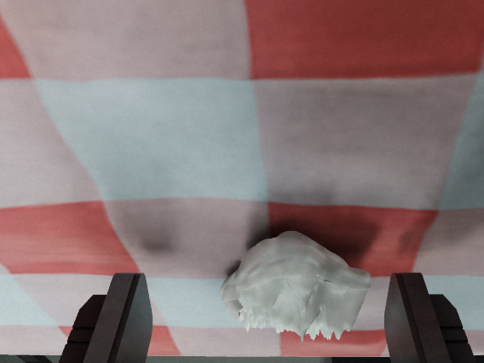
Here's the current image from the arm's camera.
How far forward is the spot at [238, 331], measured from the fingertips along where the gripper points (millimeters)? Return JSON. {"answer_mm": 35}
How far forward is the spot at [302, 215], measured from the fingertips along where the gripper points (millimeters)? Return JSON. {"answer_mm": 6}
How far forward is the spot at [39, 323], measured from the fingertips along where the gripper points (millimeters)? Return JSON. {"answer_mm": 36}
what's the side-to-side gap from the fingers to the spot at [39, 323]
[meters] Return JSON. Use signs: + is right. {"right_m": -0.084}
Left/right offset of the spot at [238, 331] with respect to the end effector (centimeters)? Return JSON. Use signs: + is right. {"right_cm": -1.2}
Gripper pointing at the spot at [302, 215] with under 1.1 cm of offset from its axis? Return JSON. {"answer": false}
